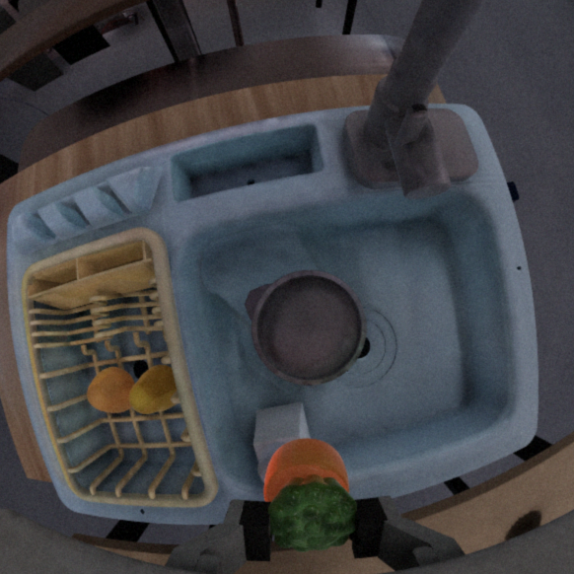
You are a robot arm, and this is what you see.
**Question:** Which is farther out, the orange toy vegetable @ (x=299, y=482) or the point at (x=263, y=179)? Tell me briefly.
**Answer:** The point at (x=263, y=179) lies farther out.

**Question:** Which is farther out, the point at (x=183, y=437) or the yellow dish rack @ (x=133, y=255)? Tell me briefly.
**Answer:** The yellow dish rack @ (x=133, y=255) lies farther out.

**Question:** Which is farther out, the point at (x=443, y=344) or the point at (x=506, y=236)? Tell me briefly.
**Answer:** The point at (x=443, y=344) lies farther out.

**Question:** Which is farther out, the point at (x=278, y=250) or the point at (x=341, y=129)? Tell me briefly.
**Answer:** The point at (x=278, y=250) lies farther out.

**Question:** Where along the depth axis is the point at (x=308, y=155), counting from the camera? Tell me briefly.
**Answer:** Roughly 21.8 centimetres from the viewpoint.

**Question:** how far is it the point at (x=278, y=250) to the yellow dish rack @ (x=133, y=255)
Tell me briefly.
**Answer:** Close to 10.6 centimetres.

